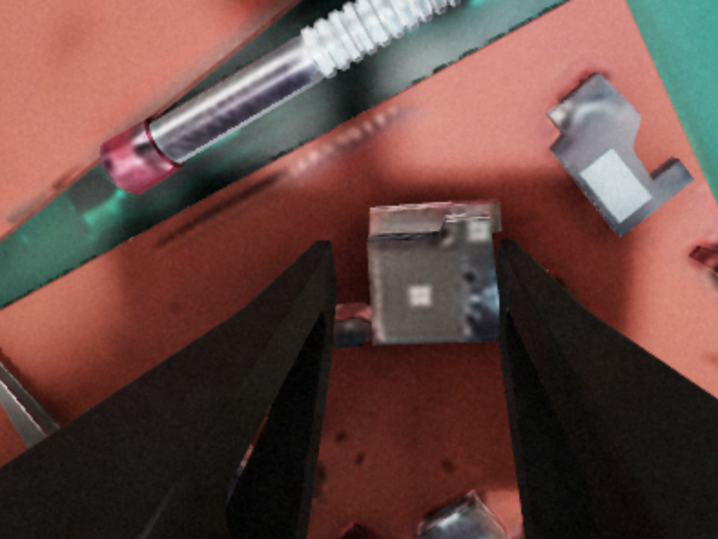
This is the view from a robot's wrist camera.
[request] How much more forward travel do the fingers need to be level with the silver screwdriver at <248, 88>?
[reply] 1.4cm.
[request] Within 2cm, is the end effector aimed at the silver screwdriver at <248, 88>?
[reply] Nope.
